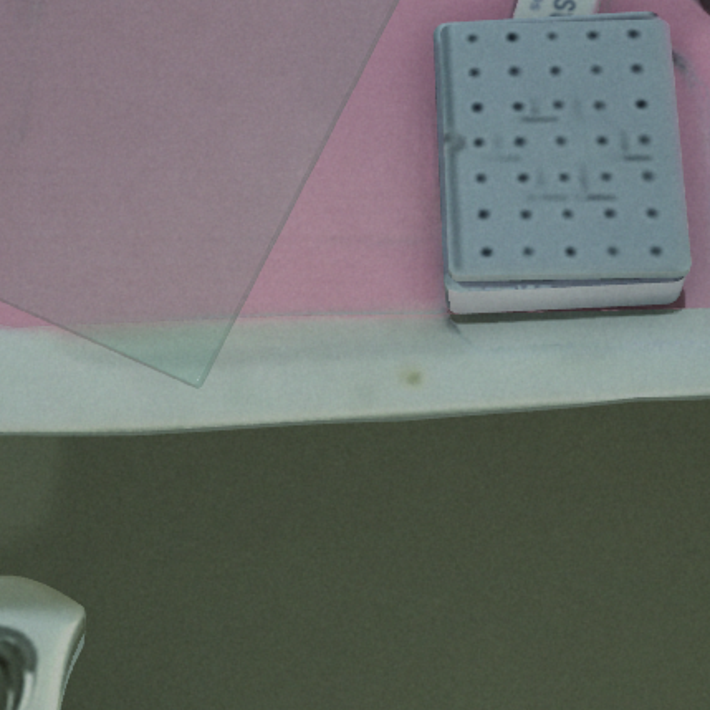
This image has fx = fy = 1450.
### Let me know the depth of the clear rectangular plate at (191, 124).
32.7 centimeters

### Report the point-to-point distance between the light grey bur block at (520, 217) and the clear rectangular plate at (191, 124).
8.0 centimeters

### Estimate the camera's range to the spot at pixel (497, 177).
30.2 centimeters

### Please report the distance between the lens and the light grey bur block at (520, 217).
29.9 centimeters

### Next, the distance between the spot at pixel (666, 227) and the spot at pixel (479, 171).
4.1 centimeters

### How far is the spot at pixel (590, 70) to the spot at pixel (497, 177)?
3.2 centimeters

